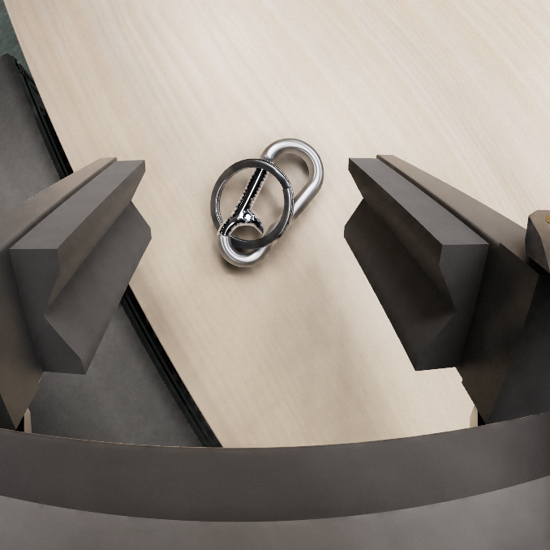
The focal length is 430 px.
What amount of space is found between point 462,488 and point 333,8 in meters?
0.185

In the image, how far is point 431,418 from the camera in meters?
0.145

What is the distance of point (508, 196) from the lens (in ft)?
0.505

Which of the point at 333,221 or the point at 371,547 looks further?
the point at 333,221

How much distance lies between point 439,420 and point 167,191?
129mm

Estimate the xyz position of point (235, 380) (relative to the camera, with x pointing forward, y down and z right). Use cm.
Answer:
(14.4, 3.6, -1.3)

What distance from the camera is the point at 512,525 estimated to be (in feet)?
0.058

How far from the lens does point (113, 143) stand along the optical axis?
0.148 metres

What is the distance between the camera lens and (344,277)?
0.148 metres

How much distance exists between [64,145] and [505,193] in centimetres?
17.5

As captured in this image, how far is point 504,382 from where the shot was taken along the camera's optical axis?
0.166ft

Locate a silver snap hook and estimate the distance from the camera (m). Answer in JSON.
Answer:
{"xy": [298, 147], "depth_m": 0.142}

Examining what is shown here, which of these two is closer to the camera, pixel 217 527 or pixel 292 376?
pixel 217 527

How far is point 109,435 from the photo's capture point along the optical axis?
1.134 feet

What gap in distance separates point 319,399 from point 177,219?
0.079 m

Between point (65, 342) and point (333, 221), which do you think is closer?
point (65, 342)

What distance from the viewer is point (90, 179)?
82 millimetres

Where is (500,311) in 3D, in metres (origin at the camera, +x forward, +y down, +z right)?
(0.052, 0.005, 0.030)
